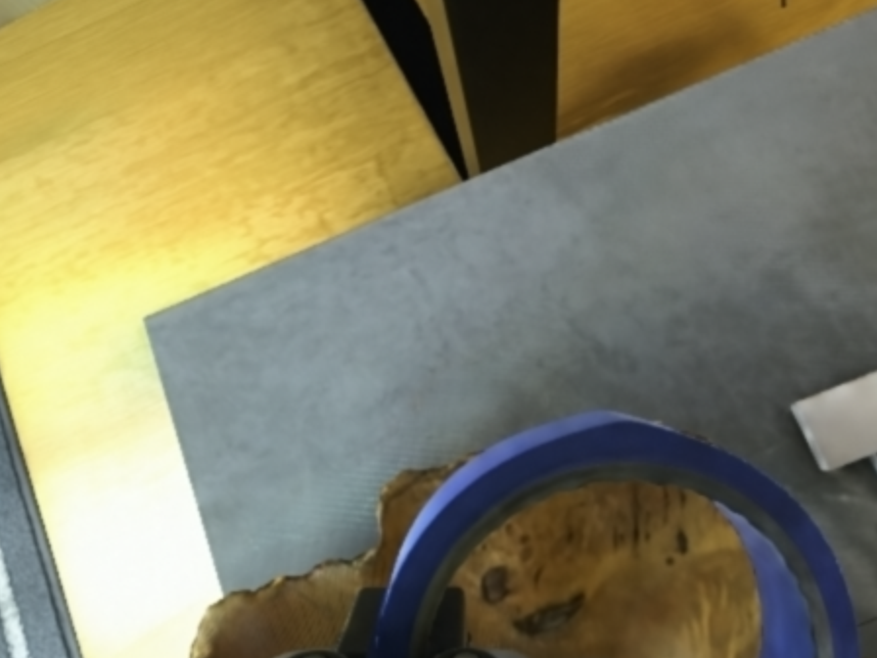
Operator: How much reach is still needed along the approach axis to get level with the white rectangular block in centimeters?
Robot: 10.8 cm
Operator: How far must the arm move sideways so the gripper is aligned with the white rectangular block in centimeters?
Robot: 15.2 cm to the right
Operator: From the hand camera, give the white rectangular block's vertical offset from the gripper centerline. Use centimeters.
Robot: 3.1 cm up
